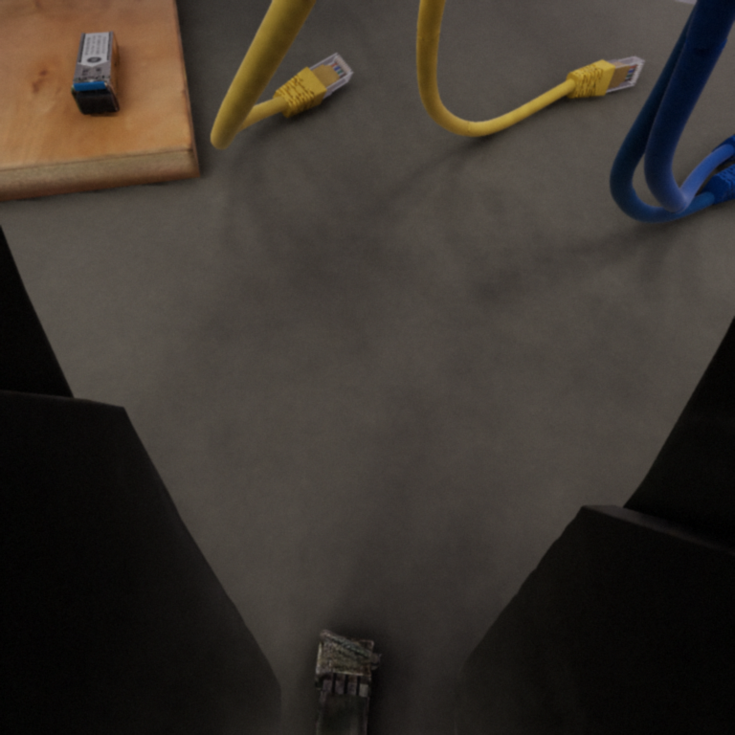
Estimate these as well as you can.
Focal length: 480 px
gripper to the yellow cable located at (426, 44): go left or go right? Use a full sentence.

The yellow cable located at (426, 44) lies to the gripper's right.

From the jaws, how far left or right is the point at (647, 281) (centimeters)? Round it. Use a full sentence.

Measured left/right from the fingertips, the point at (647, 281) sits 10 centimetres right.

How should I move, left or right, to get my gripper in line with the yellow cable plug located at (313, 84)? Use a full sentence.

With respect to the fingers, the yellow cable plug located at (313, 84) is located on the left.

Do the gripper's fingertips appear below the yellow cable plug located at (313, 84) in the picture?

Yes.

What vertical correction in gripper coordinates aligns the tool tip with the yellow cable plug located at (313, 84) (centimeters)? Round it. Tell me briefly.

It's 18 centimetres up in the gripper's frame.

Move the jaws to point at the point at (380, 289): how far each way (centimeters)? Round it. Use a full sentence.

The in-plane displacement between the gripper axis and the point at (380, 289) amounts to 0 centimetres right and 8 centimetres up.

